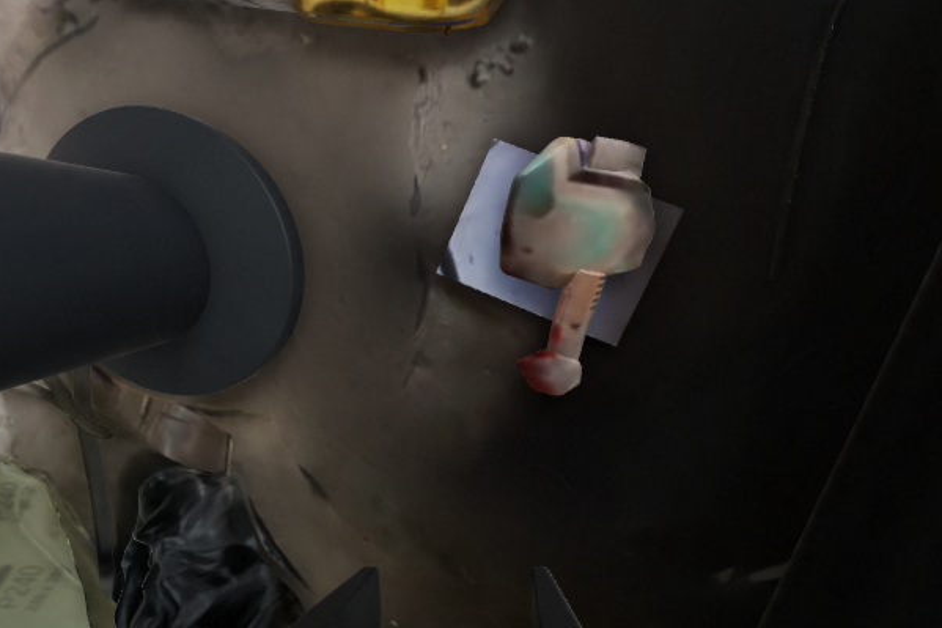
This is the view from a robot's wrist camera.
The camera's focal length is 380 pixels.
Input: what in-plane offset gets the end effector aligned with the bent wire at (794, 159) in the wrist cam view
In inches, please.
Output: right: 5.6 inches / up: 4.5 inches
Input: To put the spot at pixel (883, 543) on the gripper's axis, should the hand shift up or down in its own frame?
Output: down
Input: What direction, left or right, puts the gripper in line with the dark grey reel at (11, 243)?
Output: left
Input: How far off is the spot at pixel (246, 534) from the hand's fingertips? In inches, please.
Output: 9.8 inches
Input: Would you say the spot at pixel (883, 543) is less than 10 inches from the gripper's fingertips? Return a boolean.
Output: true
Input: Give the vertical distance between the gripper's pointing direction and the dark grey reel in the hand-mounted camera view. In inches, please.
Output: up: 2.9 inches
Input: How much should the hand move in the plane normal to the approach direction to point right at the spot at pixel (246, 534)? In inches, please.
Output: left: 6.4 inches / down: 4.3 inches
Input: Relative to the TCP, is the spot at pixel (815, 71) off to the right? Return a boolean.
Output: true
